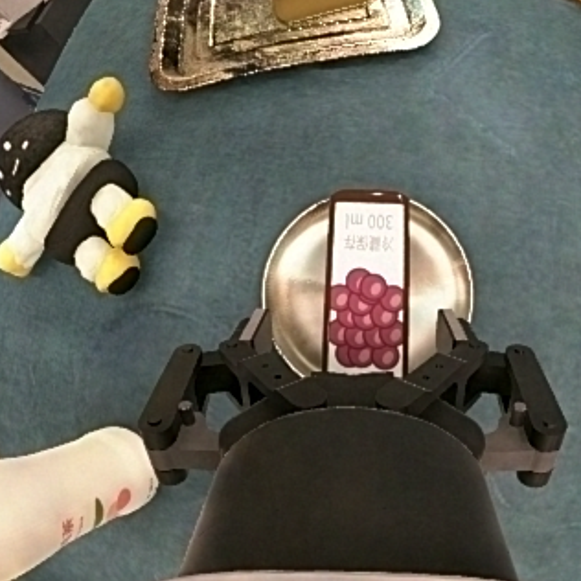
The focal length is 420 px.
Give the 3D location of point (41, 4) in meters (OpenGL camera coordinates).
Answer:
(-0.348, 0.352, -0.393)

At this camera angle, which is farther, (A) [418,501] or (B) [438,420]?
(B) [438,420]

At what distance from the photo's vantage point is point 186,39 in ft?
1.113

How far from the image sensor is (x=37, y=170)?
277 millimetres

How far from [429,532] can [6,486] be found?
194 mm

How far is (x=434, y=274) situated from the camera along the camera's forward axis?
273mm

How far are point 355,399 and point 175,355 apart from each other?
7.6 centimetres

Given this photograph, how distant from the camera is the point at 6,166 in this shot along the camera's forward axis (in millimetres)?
268

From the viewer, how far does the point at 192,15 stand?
344 millimetres

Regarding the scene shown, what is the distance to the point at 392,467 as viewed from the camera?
2.88 inches

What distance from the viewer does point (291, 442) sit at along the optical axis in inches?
3.31

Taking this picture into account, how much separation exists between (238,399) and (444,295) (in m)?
0.166

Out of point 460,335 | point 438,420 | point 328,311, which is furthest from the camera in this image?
point 328,311

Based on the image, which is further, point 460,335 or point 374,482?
point 460,335

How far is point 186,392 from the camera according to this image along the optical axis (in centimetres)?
14.6

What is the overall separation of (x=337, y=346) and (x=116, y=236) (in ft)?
0.533

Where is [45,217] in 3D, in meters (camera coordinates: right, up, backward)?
(-0.178, 0.046, -0.264)
